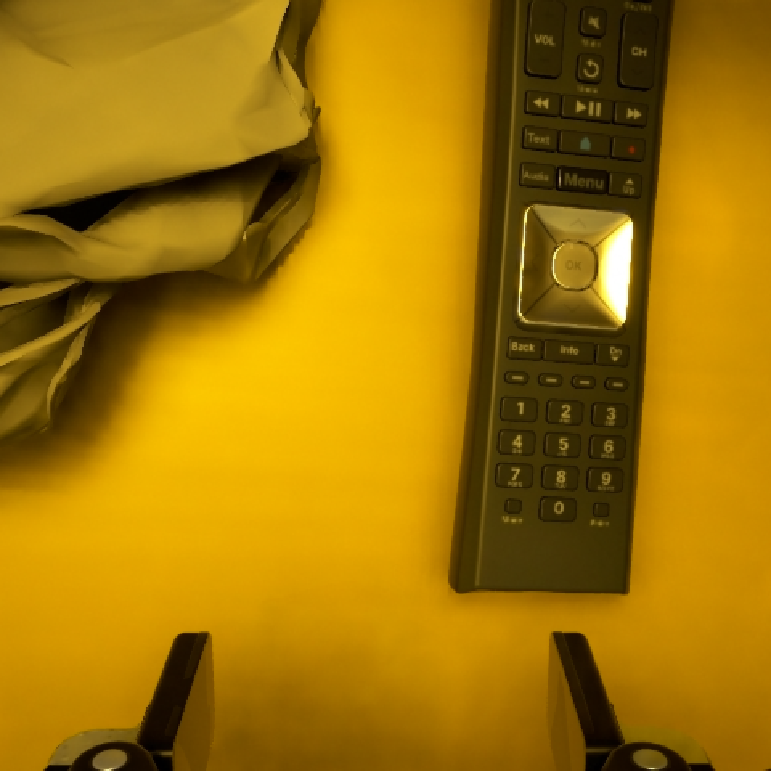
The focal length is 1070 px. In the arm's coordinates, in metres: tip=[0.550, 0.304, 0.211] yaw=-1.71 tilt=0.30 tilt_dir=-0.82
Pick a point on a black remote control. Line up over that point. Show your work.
Black remote control: at (571, 399)
Spot straight below the gripper: (308, 554)
Gap right in the image ≈ 0.072 m
Gap up in the image ≈ 0.046 m
Image right, in the arm's axes = (cos(yaw), sin(yaw)) = (cos(-1.71), sin(-1.71)) = (-0.139, -0.990)
Image up, in the arm's axes = (-sin(yaw), cos(yaw)) = (0.990, -0.139)
Move = gap right × image right + gap up × image up = 0.072 × (-0.139, -0.990) + 0.046 × (0.990, -0.139) = (0.036, -0.078) m
Goal = tip + move = (0.550, 0.304) + (0.036, -0.078) = (0.586, 0.226) m
Length of the move = √(0.036² + (-0.078)²) = 0.086 m
Lined up before the move (within 0.02 m)? 0.086 ≥ 0.02, so no
